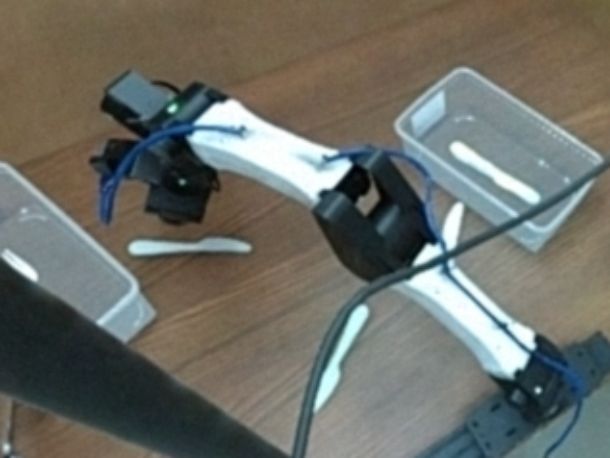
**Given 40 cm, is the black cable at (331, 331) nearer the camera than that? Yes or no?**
yes

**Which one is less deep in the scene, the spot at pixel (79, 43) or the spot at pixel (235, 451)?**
the spot at pixel (235, 451)

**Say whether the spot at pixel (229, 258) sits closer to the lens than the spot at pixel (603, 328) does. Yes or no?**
no

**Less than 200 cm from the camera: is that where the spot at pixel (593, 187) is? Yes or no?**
yes

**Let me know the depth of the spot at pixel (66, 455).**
97.2 cm

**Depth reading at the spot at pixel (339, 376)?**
93.2 cm

